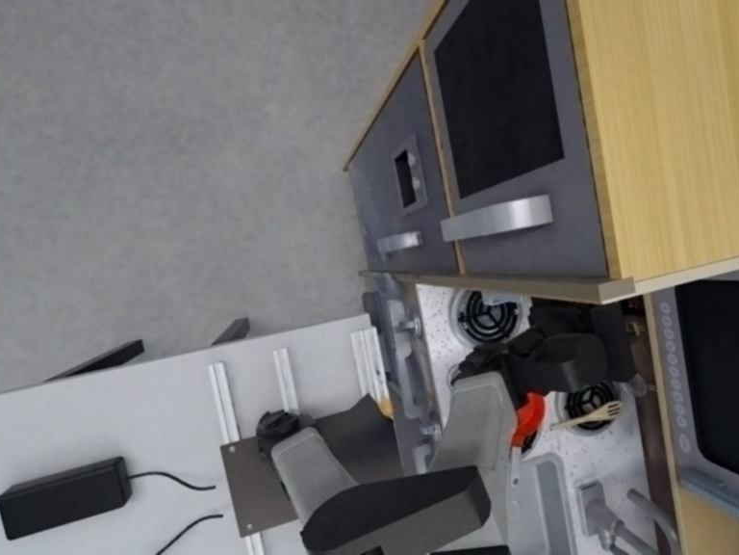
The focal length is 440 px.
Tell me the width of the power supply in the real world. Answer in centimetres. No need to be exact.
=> I'd say 6 centimeters.
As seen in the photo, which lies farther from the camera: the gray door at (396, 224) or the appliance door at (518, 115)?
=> Farther: the gray door
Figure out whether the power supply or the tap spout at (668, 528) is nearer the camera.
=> The power supply is in front.
